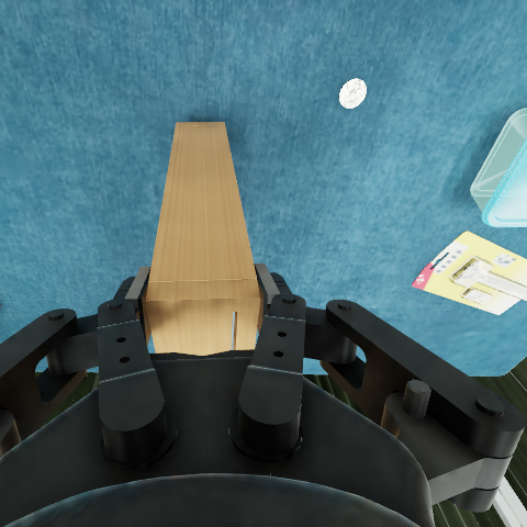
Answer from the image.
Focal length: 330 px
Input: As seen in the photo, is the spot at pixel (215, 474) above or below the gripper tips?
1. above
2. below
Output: 2
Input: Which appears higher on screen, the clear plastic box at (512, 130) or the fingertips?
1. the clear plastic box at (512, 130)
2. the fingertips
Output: 1
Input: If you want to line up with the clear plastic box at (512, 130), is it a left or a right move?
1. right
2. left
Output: 1
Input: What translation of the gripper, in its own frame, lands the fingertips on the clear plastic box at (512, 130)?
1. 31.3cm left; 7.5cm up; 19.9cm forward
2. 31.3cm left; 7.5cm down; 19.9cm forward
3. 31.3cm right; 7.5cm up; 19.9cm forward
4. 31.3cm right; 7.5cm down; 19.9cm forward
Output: 3
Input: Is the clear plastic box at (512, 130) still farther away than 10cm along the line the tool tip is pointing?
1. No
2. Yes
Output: 2
